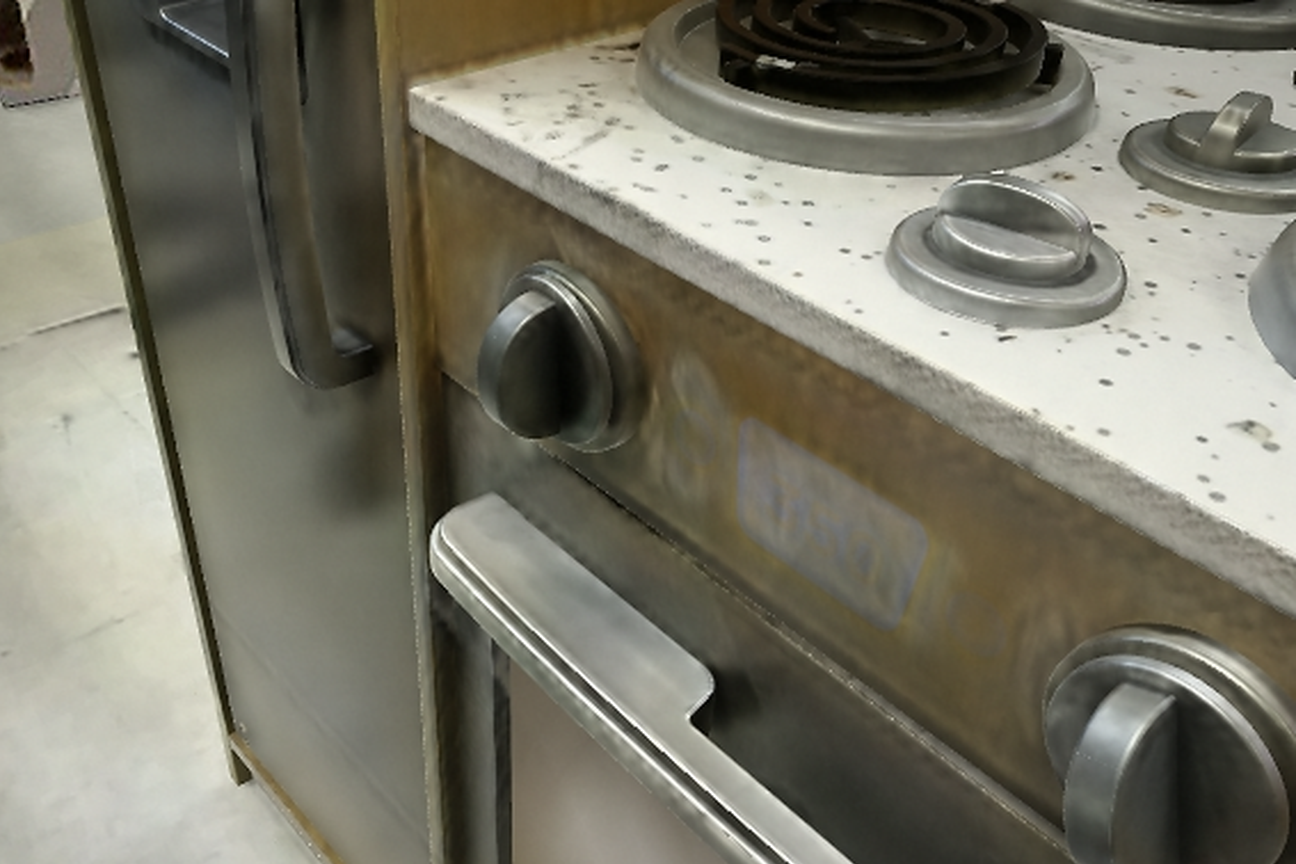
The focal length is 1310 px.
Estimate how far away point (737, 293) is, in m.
0.310
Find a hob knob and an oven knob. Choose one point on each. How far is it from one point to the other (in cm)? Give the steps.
Hob knob: pixel (1246, 131), depth ≈ 33.6 cm
Oven knob: pixel (1196, 764), depth ≈ 24.6 cm
Difference in the image plane ≈ 15.8 cm
Depth difference = 33.6 - 24.6 = 9.0 cm
Distance = √(difference in the image plane² + depth difference²) = √(15.8² + 9.0²) = 18.2 cm
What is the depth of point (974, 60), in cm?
36.2
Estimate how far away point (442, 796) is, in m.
0.588
